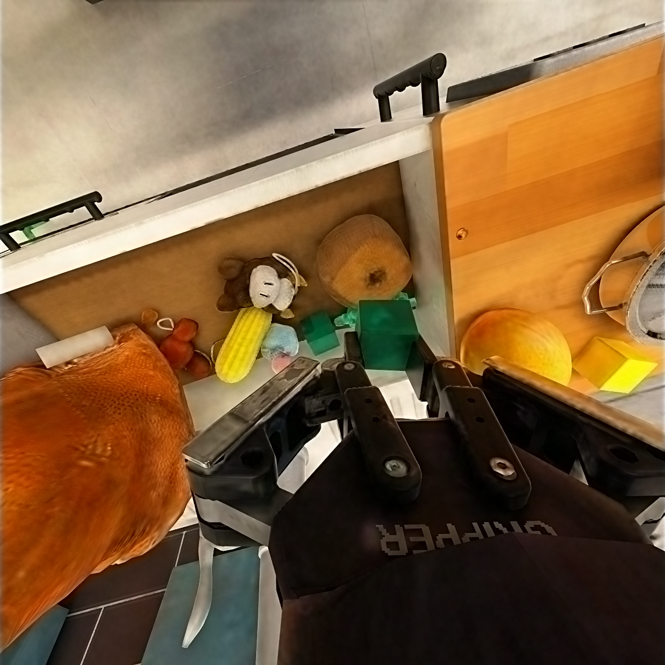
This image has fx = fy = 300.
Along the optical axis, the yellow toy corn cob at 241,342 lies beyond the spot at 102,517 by 10.9 cm.
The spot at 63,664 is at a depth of 25.1 cm.
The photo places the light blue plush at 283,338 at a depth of 27.9 cm.
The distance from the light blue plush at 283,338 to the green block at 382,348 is 14.2 cm.
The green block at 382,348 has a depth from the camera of 15.6 cm.
